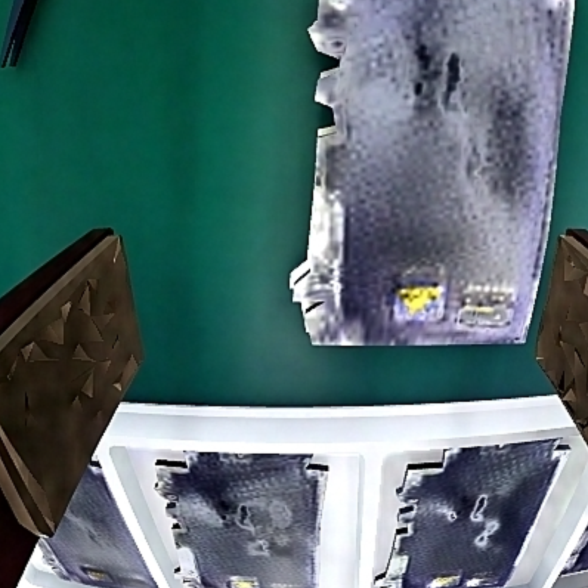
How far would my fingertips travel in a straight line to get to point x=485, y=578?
The gap is 159 mm.
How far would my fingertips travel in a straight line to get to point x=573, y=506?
The gap is 136 mm.
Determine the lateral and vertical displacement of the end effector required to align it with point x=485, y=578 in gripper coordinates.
It's 58 mm right and 144 mm down in the gripper's frame.
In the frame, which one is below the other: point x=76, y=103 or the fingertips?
The fingertips appear below point x=76, y=103 in the frame.
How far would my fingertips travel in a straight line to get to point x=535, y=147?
The gap is 56 mm.
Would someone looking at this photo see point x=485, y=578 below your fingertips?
Yes.
